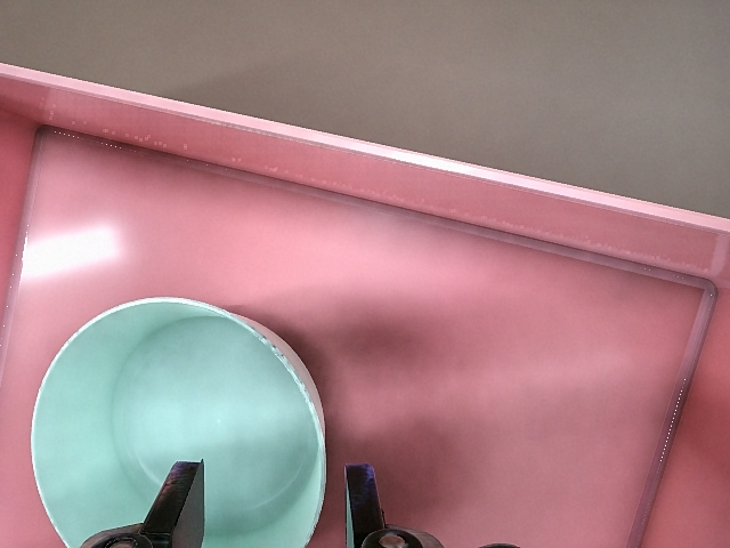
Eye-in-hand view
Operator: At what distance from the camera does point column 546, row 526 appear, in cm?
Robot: 24.6
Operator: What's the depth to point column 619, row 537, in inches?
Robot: 9.5
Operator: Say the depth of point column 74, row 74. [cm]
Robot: 27.2
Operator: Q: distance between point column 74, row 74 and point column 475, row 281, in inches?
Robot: 8.2
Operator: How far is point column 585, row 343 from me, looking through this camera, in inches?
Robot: 9.4
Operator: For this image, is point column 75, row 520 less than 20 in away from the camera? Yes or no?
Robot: yes
